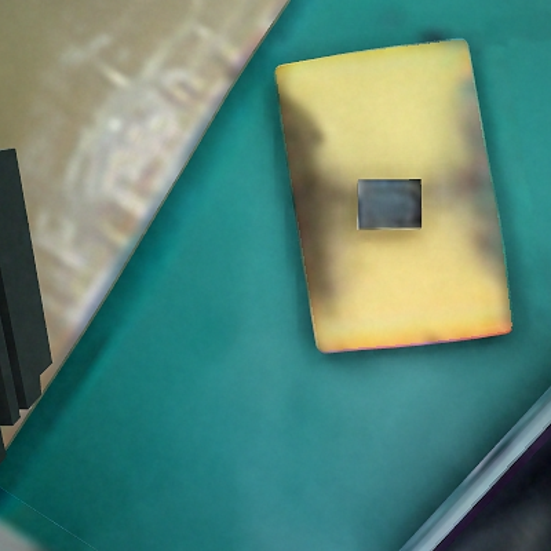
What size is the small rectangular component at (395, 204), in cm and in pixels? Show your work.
Real size ≈ 1.3 cm
Edges: (358, 204), (421, 204)
Size in the image = 421 − 358 = 63 px
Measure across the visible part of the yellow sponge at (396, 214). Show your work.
Real size ≈ 6.4 cm
Edges: (370, 49), (417, 345)
Size in the image = √((417 − 370)² + (345 − 49)²) = 300 px
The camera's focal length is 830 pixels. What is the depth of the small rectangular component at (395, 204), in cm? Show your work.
Distance from the camera = focal length × real size / size in the image = 830 × 1.3 / 63 = 17.1 cm
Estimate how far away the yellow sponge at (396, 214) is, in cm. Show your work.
Distance from the camera = focal length × real size / size in the image = 830 × 6.4 / 300 = 17.7 cm
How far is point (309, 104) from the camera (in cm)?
17.7
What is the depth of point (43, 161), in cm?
17.6
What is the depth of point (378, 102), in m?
0.18
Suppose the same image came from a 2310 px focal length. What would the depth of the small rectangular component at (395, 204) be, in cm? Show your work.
Distance from the camera = focal length × real size / size in the image = 2310 × 1.3 / 63 = 47.7 cm
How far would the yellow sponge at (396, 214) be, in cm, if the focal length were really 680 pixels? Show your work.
Distance from the camera = focal length × real size / size in the image = 680 × 6.4 / 300 = 14.5 cm
